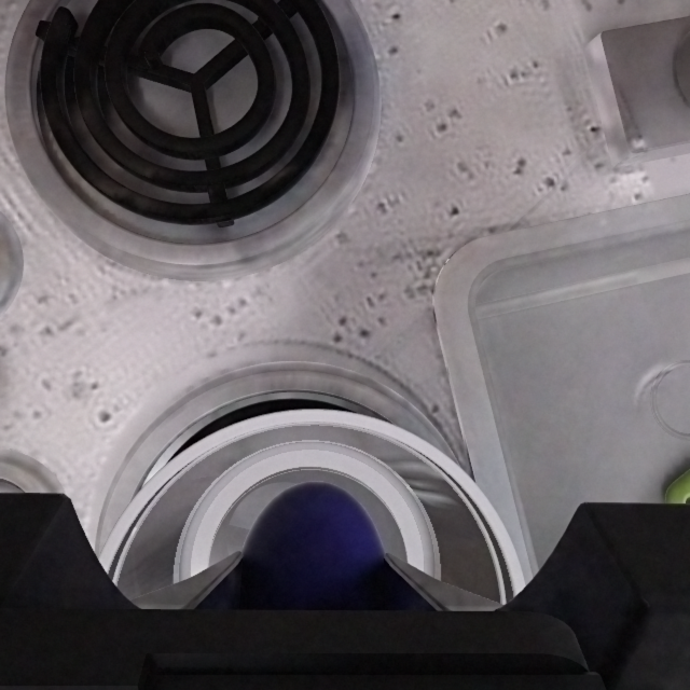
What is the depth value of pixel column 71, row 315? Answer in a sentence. From the lens, pixel column 71, row 315 is about 21.1 centimeters away.
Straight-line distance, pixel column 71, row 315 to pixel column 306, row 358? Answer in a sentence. The segment joining pixel column 71, row 315 and pixel column 306, row 358 has a length of 8.6 centimeters.
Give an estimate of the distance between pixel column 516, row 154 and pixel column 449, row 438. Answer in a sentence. Going straight from pixel column 516, row 154 to pixel column 449, row 438 covers 11.3 centimeters.
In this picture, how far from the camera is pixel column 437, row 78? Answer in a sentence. Measured from the camera, pixel column 437, row 78 is 22.8 centimeters away.
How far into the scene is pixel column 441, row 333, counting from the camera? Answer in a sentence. Looking through the camera, pixel column 441, row 333 is about 21.8 centimeters away.
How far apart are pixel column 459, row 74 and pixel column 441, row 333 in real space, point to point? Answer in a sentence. The straight-line distance between pixel column 459, row 74 and pixel column 441, row 333 is 10.2 centimeters.
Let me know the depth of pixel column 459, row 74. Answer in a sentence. Pixel column 459, row 74 appears at a camera distance of 22.9 centimeters.
